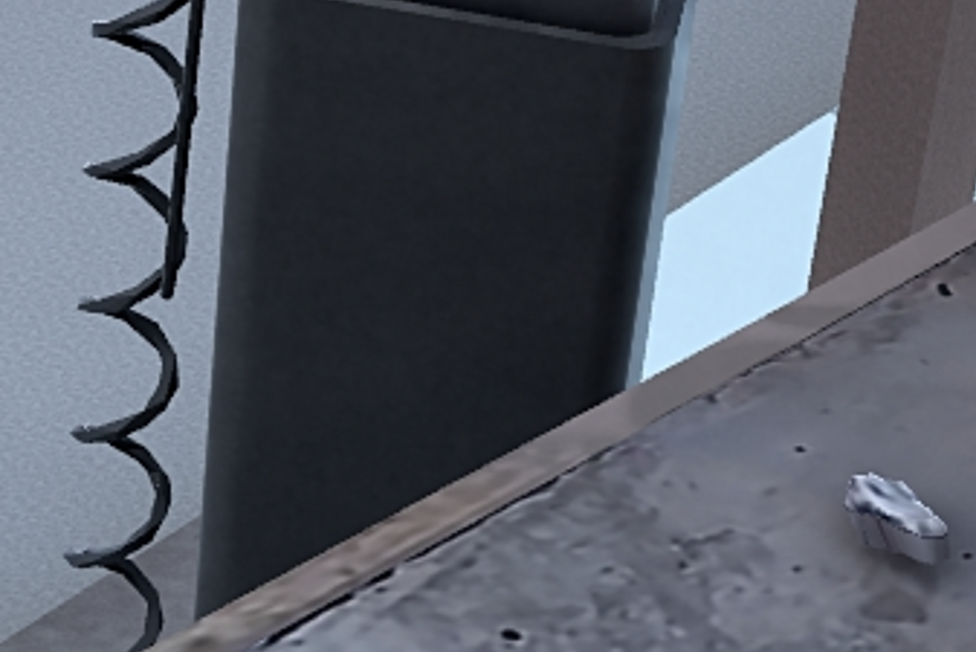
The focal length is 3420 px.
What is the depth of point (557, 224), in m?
1.116
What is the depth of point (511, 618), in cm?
80.4
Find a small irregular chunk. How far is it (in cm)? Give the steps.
Location: (899, 508)
Endpoints: (846, 502), (946, 532)
Size in pixels = √((946 - 846)² + (532 - 502)²) = 104 px
Physical size ≈ 2.6 cm
Distance from the camera = focal length · physical size / size in pixels = 3420 · 2.6 / 104 = 85.5 cm
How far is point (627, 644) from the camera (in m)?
0.803
